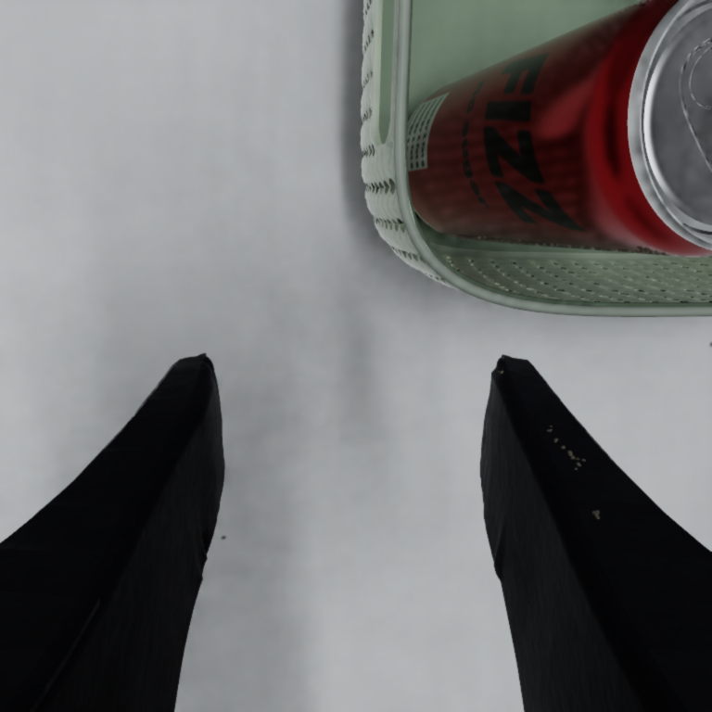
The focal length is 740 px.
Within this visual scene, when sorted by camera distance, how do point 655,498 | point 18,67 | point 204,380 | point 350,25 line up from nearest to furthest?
1. point 204,380
2. point 18,67
3. point 350,25
4. point 655,498

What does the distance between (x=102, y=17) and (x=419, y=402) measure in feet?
0.597

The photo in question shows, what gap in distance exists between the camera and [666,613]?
0.069m

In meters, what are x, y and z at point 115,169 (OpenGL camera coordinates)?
(-0.084, 0.065, -0.258)

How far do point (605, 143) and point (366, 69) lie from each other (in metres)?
0.092

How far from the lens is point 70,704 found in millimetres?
64

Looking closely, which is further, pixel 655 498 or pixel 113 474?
pixel 655 498

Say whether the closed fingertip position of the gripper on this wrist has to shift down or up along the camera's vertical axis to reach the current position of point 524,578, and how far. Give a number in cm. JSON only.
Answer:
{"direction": "down", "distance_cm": 2.0}

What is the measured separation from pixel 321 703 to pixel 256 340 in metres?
0.160

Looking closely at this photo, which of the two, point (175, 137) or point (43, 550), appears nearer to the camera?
point (43, 550)

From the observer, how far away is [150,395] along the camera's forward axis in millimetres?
108

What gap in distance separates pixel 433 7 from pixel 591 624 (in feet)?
0.831

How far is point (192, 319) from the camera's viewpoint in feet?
0.901

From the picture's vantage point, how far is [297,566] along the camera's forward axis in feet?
0.996

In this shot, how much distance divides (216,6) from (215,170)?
0.055 metres

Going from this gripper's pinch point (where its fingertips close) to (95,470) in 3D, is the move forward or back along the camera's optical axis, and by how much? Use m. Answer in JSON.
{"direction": "back", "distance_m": 0.030}

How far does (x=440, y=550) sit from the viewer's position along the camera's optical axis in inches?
12.61

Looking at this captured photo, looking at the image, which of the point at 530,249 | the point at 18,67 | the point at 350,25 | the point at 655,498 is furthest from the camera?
the point at 655,498

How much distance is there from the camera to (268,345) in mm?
284

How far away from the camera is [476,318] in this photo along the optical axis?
0.305m

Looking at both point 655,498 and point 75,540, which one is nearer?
point 75,540

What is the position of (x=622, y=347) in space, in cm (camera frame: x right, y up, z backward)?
(11.7, 0.4, -32.6)

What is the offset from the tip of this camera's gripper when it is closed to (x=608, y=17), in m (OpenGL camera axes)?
(0.057, 0.084, -0.043)

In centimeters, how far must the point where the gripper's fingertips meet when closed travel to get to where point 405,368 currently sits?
18.0

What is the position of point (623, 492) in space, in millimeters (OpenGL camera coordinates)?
(32, -16, -88)

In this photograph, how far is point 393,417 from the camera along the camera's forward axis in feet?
0.995
